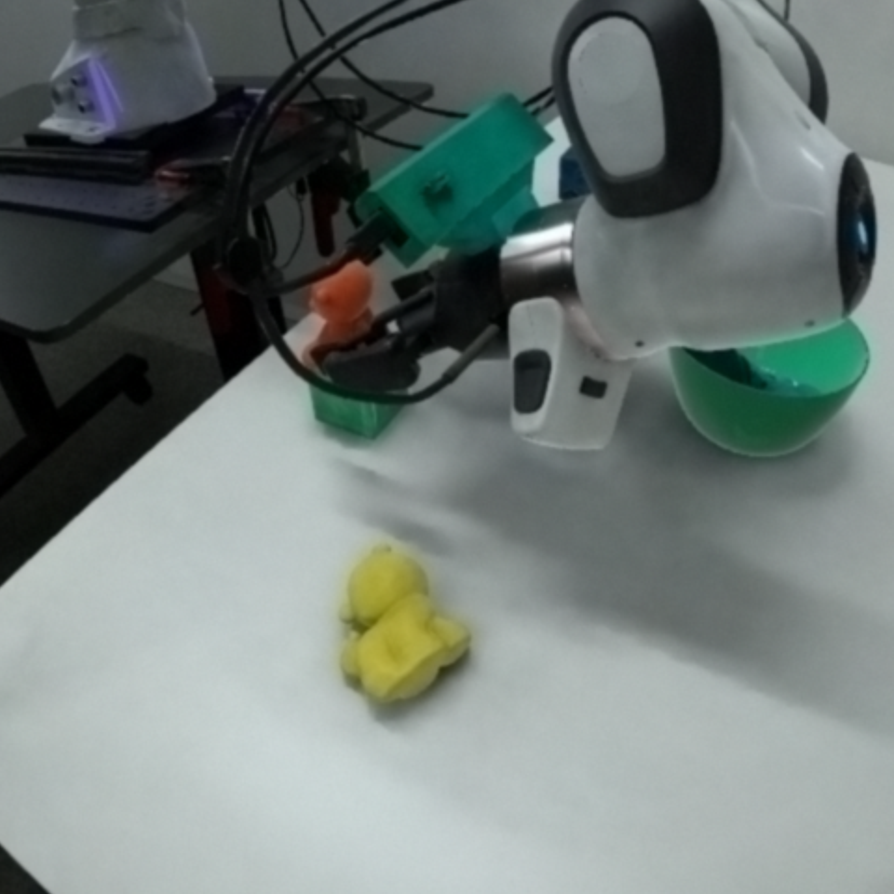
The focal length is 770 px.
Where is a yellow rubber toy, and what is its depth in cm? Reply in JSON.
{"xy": [399, 667], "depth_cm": 38.9}
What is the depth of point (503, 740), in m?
0.38
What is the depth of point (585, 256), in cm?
34.0
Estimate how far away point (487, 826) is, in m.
0.35
